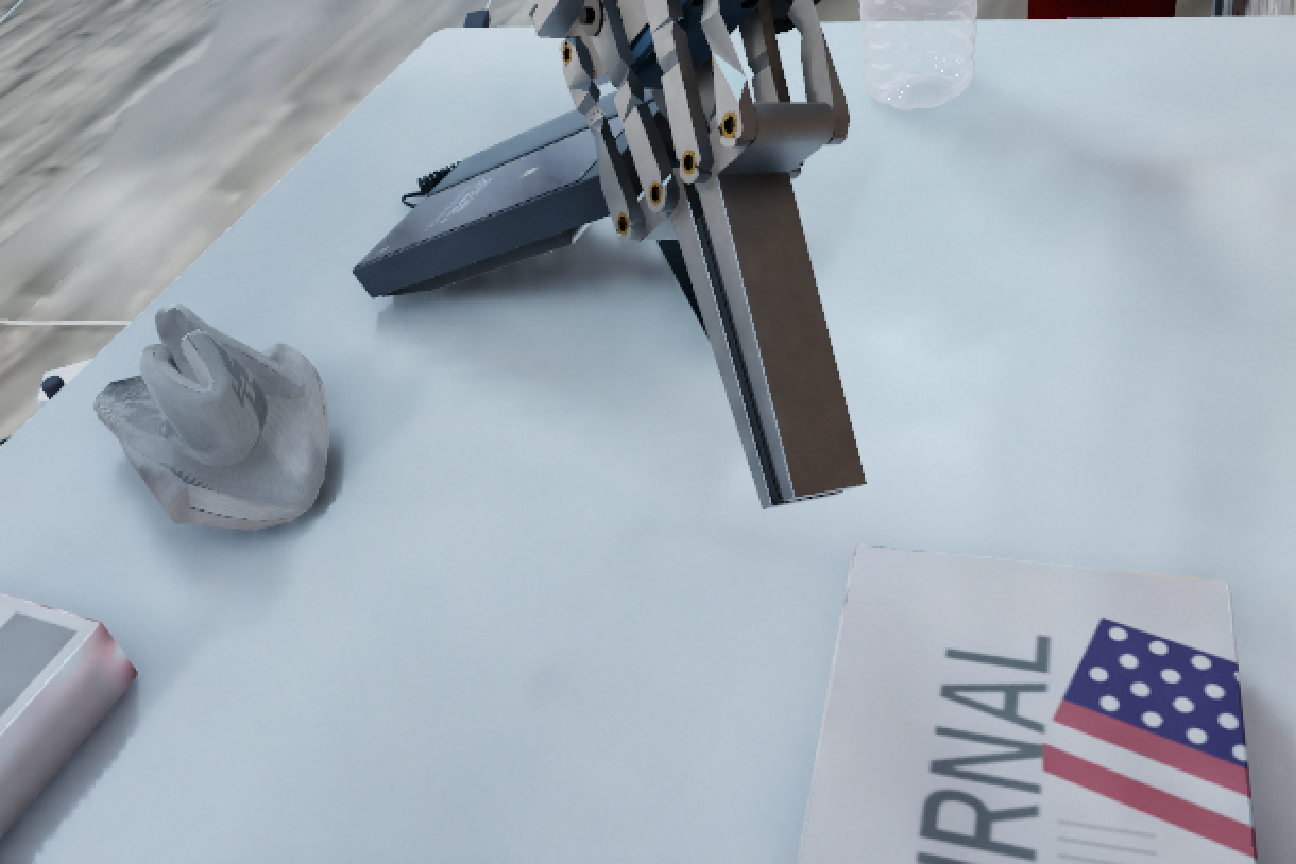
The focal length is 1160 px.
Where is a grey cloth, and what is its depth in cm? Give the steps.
Pixel: (196, 453)
Opposite edges: (176, 523), (246, 344)
Size in pixels = sqrt((246 - 176)^2 + (523 - 344)^2) = 192 px
Actual size: about 8.9 cm
Depth = focal length * actual size / size in pixels = 1160 * 8.9 / 192 = 53.8 cm
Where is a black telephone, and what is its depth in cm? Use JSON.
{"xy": [459, 245], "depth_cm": 57.2}
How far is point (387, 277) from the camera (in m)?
0.616
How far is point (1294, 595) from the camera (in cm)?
39.4
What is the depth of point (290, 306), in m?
0.661
